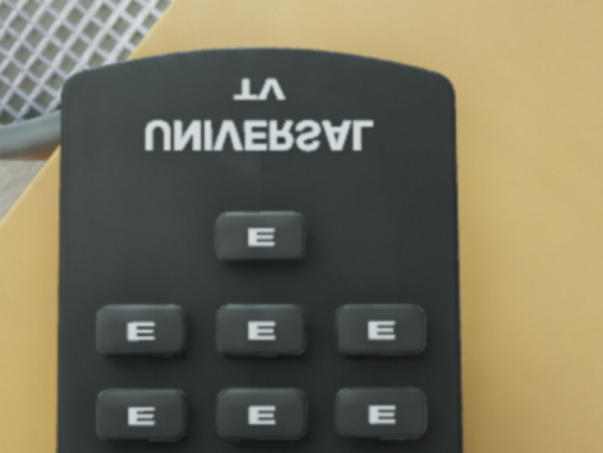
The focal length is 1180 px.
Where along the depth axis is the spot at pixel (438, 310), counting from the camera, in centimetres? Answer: 14.1
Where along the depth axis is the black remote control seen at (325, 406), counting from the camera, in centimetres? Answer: 13.9
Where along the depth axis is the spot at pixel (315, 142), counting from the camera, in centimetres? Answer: 14.0
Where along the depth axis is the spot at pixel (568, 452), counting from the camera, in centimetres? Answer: 19.1
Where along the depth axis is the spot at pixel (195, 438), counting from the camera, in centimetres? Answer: 13.8
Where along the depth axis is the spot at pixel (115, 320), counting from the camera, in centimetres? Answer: 13.5
